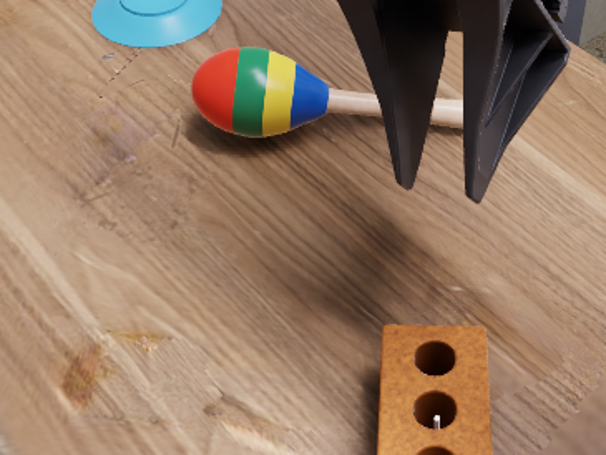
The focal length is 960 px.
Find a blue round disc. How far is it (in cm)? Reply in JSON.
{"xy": [185, 15], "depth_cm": 70.2}
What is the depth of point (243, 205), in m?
0.586
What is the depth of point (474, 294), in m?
0.542
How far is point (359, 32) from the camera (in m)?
0.402
